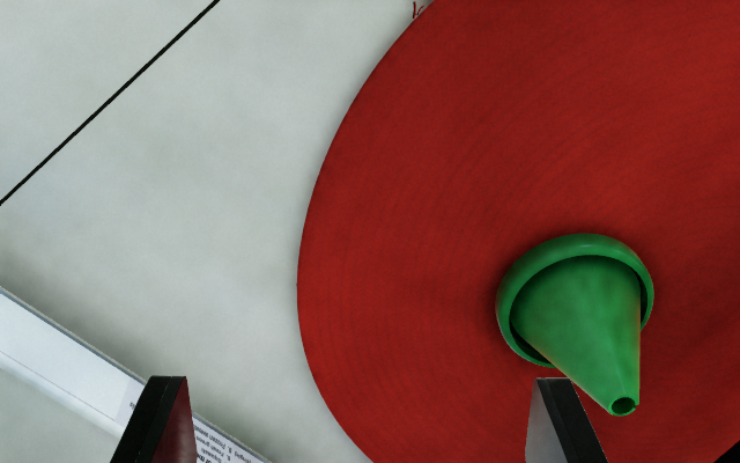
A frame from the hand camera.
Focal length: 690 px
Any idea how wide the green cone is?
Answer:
0.060m
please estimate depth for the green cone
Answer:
0.288m
